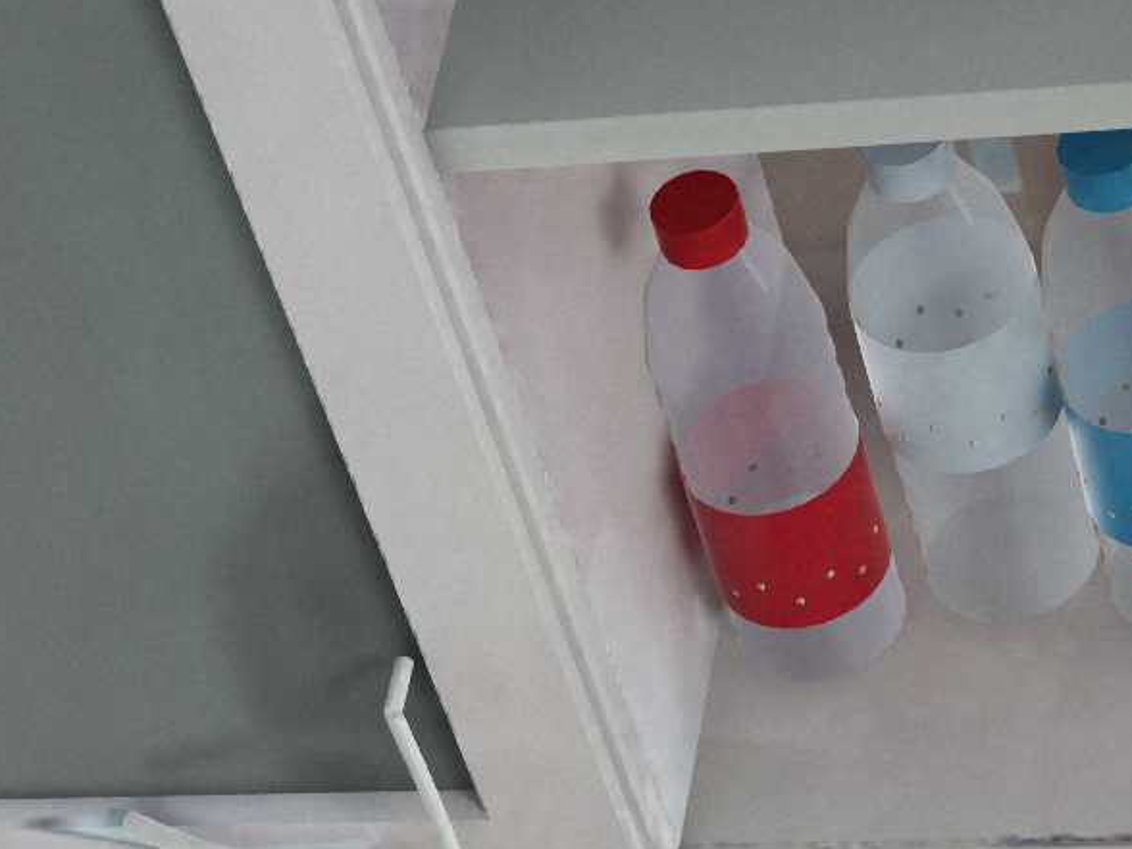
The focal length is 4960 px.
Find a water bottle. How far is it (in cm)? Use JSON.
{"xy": [803, 555], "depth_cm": 169.4}
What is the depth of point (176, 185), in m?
1.49
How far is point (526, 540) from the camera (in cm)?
158.2
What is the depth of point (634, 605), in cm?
167.5
